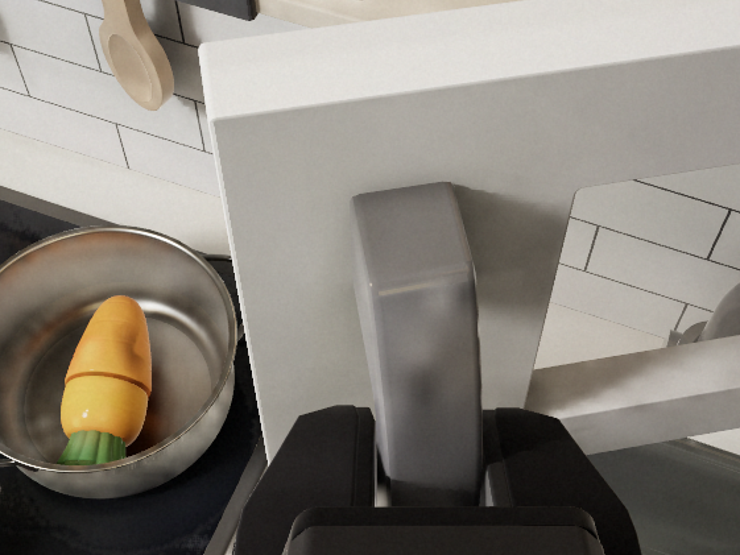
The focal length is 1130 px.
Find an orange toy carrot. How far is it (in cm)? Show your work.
Location: (116, 414)
Edges: (65, 376), (151, 388)
Size in pixels = √((151 - 65)² + (388 - 376)²) = 87 px
Actual size ≈ 3.7 cm
Distance = focal length × actual size / size in pixels = 1130 × 3.7 / 87 = 48.1 cm
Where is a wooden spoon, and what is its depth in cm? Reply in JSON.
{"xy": [133, 59], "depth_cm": 49.1}
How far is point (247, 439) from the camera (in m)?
0.517
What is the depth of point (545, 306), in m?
0.173
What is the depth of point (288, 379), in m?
0.178
